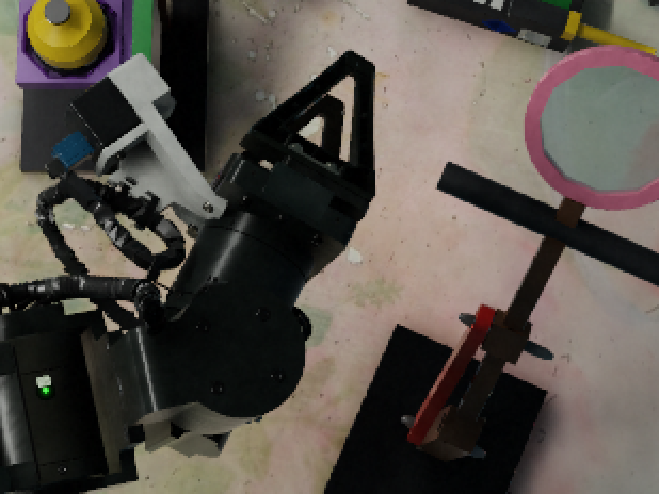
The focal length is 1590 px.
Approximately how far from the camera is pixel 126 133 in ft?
2.495

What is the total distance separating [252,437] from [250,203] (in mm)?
373

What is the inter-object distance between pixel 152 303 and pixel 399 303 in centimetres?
47.7

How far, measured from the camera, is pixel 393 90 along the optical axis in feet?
3.699

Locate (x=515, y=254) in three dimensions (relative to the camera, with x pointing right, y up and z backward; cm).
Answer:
(12.8, -0.5, -111.2)

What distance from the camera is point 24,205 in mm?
1101

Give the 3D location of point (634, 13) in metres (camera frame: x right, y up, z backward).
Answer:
(0.219, 0.168, -1.145)

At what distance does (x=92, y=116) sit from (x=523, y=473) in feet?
1.518

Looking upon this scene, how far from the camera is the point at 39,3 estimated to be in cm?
97.2

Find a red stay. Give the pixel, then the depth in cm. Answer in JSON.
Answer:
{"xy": [421, 429], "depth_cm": 101.8}

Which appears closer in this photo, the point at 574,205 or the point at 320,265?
the point at 320,265

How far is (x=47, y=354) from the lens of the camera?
0.709 metres

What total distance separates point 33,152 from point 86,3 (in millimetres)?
160

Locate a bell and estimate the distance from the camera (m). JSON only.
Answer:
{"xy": [65, 50], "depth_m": 0.968}

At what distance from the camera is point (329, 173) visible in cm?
74.7

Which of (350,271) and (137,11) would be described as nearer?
(137,11)

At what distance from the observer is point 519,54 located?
3.728 feet

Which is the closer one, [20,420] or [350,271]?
[20,420]

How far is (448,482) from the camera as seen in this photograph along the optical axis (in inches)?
41.92
